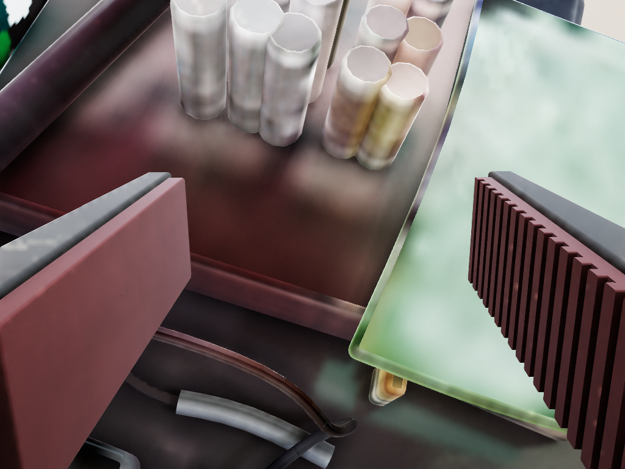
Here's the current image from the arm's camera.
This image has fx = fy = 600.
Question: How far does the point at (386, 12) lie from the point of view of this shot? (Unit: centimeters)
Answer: I'd estimate 18.1 centimeters.

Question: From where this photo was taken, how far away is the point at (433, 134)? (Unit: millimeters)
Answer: It's about 217 millimeters away.

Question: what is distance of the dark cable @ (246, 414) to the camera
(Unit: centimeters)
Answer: It's 19.6 centimeters away.

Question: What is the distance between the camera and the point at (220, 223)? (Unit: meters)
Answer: That's 0.191 meters.

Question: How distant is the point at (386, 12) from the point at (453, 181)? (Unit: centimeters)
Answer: Close to 5.8 centimeters.

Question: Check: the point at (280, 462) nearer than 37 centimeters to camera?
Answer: yes

